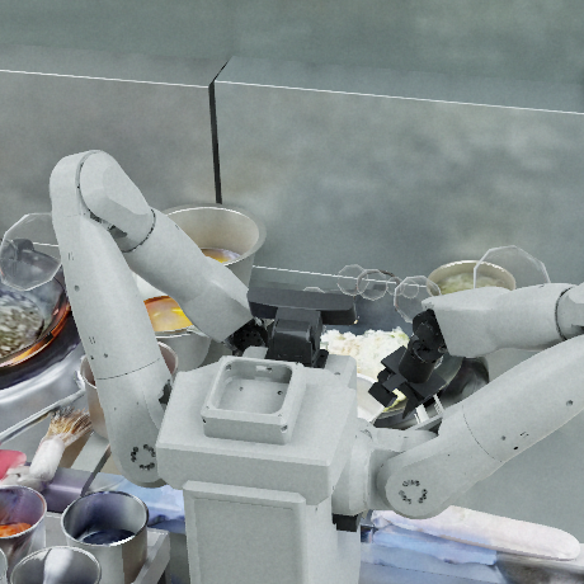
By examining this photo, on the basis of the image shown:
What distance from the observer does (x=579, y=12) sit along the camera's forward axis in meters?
3.74

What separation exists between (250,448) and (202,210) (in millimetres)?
1577

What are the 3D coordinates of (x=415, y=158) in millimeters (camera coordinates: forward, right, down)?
(3872, 268, -290)

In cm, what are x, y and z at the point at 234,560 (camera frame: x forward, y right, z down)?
(264.0, -8.6, 39.9)

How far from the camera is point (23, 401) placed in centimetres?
370.0

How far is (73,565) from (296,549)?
73.5 cm

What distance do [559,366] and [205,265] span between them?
2.156 ft

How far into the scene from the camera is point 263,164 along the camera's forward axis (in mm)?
3988

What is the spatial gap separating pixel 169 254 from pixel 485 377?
97.6 cm

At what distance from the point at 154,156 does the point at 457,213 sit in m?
0.70

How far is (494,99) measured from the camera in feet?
12.40

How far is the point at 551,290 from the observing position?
2.73m

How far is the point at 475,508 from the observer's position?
3.44 meters

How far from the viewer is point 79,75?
399.8 centimetres

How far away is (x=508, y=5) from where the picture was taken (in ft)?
12.40

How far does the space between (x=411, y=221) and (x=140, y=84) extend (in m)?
0.68

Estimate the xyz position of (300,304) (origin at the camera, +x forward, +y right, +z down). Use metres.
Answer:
(2.832, 0.013, 0.019)

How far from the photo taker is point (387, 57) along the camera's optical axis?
3.92 meters
